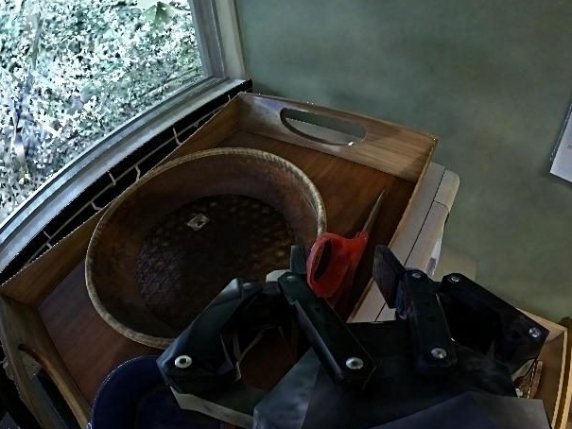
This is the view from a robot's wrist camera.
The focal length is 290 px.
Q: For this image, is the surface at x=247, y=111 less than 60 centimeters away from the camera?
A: yep
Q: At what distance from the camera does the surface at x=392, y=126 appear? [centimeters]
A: 34.9 centimeters
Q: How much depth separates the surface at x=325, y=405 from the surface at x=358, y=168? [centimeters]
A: 32.7 centimeters
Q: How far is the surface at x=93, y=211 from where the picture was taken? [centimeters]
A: 42.0 centimeters
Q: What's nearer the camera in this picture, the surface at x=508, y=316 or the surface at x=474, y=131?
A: the surface at x=508, y=316
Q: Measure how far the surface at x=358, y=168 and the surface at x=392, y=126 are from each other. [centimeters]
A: 7.7 centimeters
